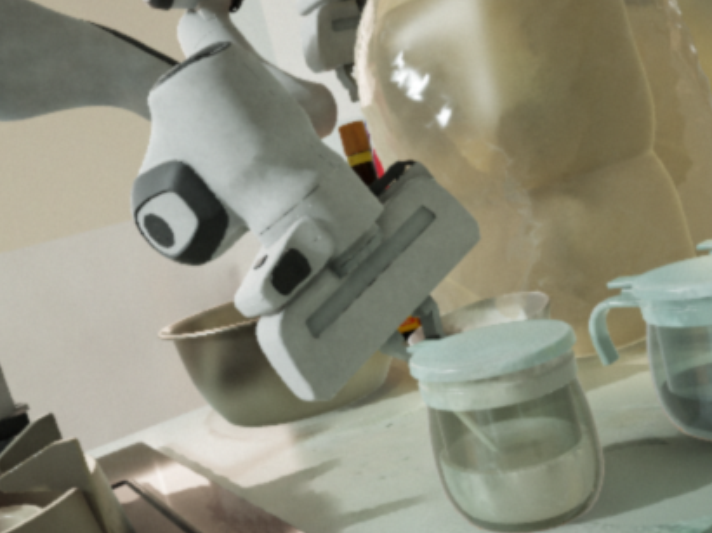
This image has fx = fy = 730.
I'm about to grab the seasoning jar seen at (507, 443). How wide is it? Use inches. Answer in JSON. -> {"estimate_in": 3.3}
What distance is the clear teal-lidded jar seen at (707, 374) from the camera at? Use inches. Answer in JSON. -> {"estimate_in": 15.4}
How far away from the viewer does the seasoning jar seen at (507, 443) sit? Use inches. Answer in JSON. -> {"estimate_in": 13.9}
